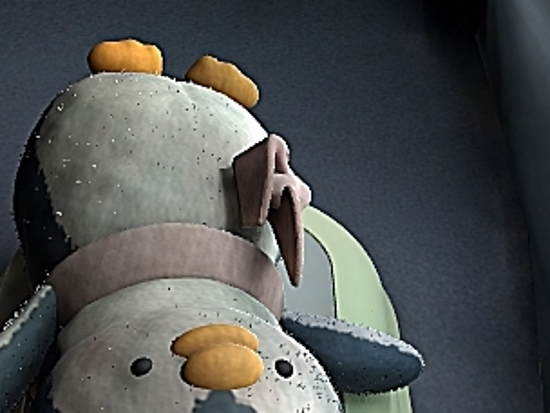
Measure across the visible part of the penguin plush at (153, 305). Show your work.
Actual span ≈ 16.1 cm
Opposite edges: (23, 258), (387, 392)
Span in the image = sqrt((387 - 23)^2 + (392 - 258)^2) = 388 px
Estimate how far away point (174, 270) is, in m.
0.34
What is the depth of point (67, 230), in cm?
35.5
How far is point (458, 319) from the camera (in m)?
0.51
